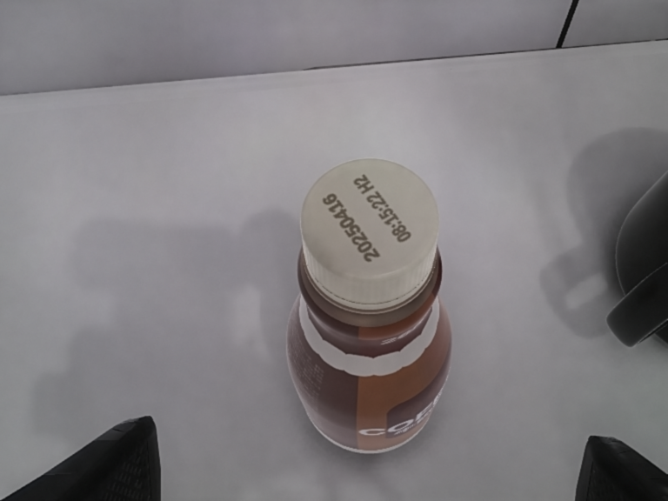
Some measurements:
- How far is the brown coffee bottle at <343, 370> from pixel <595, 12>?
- Estimated: 0.264 meters.
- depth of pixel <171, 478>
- Estimated at 0.283 meters.
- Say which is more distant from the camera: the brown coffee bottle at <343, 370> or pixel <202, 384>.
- Farther: pixel <202, 384>
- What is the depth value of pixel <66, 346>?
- Somewhere near 0.311 meters.
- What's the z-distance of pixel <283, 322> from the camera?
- About 0.311 meters from the camera.
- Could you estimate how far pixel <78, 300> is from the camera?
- About 0.320 meters from the camera.
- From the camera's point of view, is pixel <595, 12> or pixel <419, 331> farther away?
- Pixel <595, 12>, by depth.
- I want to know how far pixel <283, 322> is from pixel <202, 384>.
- ~0.046 meters
